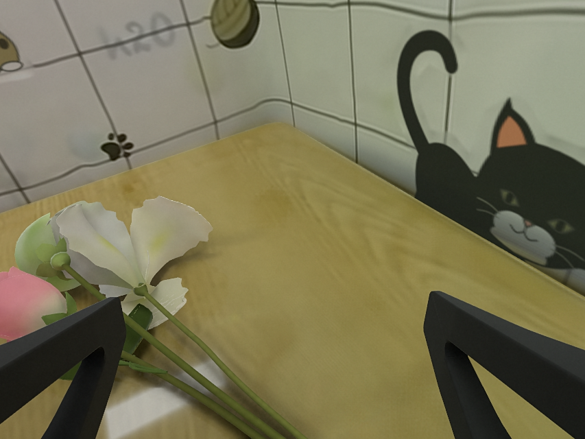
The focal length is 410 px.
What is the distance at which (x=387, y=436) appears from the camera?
203 mm

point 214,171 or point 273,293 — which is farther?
point 214,171

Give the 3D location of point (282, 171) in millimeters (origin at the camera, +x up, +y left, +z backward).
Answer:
(51, 11, -436)

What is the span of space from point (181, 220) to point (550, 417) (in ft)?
0.907

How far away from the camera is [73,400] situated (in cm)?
9.8

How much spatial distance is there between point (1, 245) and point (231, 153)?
0.846ft

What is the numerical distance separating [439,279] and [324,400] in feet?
0.389

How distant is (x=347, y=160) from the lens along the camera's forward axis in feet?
1.435

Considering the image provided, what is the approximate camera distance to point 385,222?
342 mm

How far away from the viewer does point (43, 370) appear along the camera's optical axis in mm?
80

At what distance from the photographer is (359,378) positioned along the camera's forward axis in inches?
9.07

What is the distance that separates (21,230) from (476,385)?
446 mm

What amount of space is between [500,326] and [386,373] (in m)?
0.160

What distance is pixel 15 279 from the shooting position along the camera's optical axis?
256mm

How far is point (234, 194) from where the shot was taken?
1.348 ft

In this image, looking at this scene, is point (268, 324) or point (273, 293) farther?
point (273, 293)

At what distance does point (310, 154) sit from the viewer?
0.460m

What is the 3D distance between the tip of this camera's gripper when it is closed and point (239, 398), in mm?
135

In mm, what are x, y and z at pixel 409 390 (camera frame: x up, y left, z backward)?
(-92, -63, -221)

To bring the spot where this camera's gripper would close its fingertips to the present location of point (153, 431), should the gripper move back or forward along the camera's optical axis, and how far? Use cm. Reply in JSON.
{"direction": "forward", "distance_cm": 10.0}

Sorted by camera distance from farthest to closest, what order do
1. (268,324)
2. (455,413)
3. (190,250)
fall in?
(190,250) → (268,324) → (455,413)

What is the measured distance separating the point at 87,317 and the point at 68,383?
196 mm

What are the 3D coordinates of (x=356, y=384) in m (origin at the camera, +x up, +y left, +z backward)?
(-0.092, -0.035, -0.228)

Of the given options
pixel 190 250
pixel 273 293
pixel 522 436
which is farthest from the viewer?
pixel 190 250

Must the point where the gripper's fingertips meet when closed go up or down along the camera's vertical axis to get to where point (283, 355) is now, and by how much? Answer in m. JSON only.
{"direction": "down", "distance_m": 0.056}

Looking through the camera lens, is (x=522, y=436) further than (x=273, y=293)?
No

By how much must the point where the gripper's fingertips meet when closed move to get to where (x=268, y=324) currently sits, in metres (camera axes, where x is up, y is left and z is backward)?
(-0.042, 0.010, -0.150)
